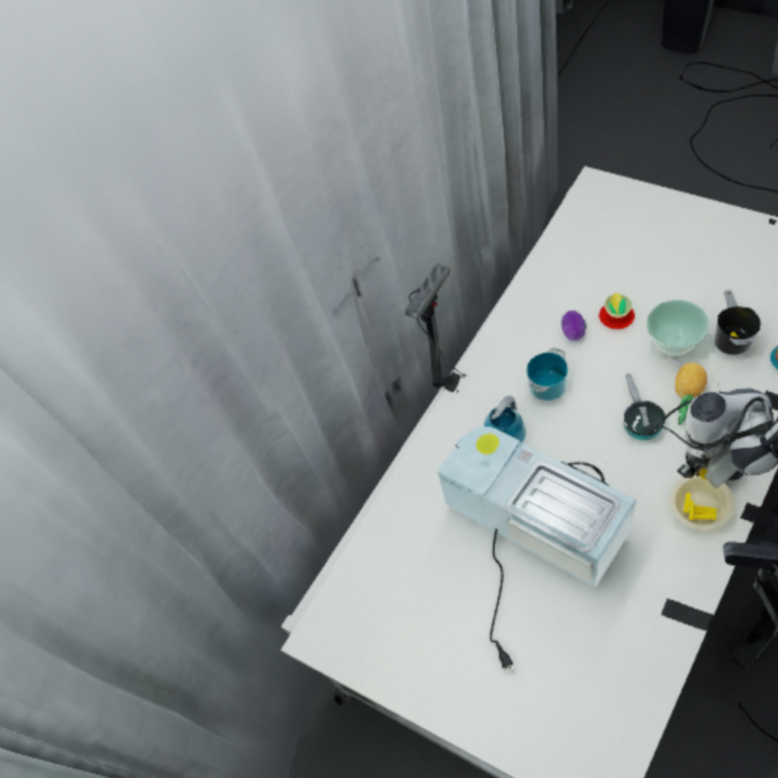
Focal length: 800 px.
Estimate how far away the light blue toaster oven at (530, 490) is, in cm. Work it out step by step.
Actual size ≈ 46.8 cm
Edges: (455, 448), (623, 542)
Apparent size = √((623 - 455)² + (542 - 448)²) = 193 px
Depth = focal length · actual size / apparent size = 800 · 46.8 / 193 = 194.0 cm
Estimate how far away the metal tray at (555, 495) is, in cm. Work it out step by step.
Actual size ≈ 22.7 cm
Edges: (521, 483), (605, 528)
Apparent size = √((605 - 521)² + (528 - 483)²) = 95 px
Depth = focal length · actual size / apparent size = 800 · 22.7 / 95 = 191.2 cm
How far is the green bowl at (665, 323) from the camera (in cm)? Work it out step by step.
Actual size ≈ 17.4 cm
Edges: (651, 339), (705, 312)
Apparent size = √((705 - 651)² + (339 - 312)²) = 60 px
Depth = focal length · actual size / apparent size = 800 · 17.4 / 60 = 232.0 cm
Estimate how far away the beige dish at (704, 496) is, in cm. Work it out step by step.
Actual size ≈ 16.0 cm
Edges: (669, 495), (733, 512)
Apparent size = √((733 - 669)² + (512 - 495)²) = 66 px
Depth = focal length · actual size / apparent size = 800 · 16.0 / 66 = 193.9 cm
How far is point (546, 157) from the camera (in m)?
3.41
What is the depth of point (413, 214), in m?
2.14
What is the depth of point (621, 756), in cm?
182.1
